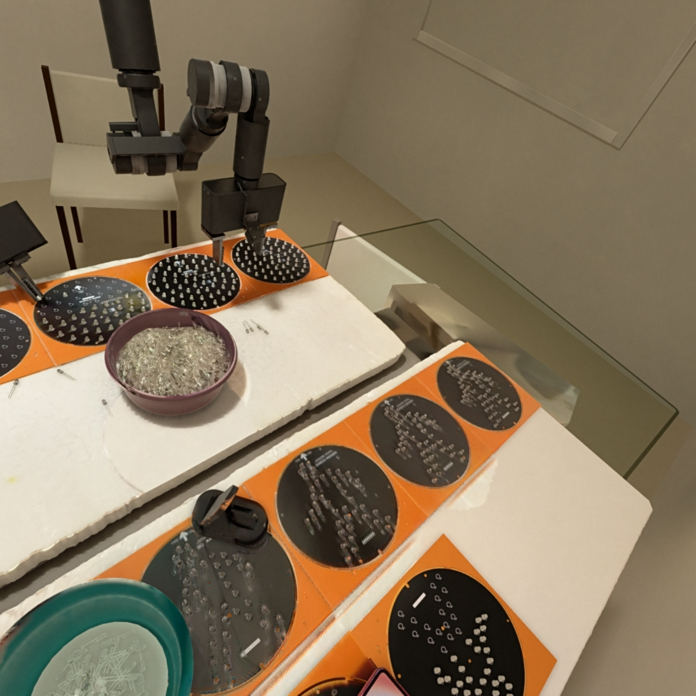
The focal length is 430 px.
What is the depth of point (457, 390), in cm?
87.5
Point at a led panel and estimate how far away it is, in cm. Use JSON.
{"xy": [391, 432], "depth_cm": 76.0}
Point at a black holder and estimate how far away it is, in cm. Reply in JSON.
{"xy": [207, 513], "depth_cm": 57.6}
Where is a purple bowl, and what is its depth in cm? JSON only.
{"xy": [113, 342], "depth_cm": 67.8}
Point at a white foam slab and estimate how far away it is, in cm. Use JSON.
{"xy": [538, 504], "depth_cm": 74.2}
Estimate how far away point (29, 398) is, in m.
0.655
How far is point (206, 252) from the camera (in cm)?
100.2
